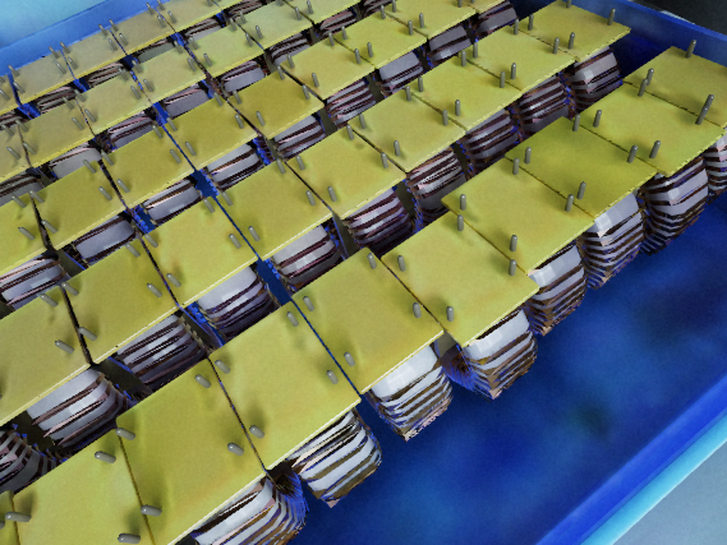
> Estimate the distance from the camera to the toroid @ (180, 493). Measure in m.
0.073 m
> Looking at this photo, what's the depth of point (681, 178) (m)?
0.093 m
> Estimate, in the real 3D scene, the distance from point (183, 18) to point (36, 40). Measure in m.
0.055 m
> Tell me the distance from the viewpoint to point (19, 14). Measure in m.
0.182 m
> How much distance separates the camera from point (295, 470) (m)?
0.078 m
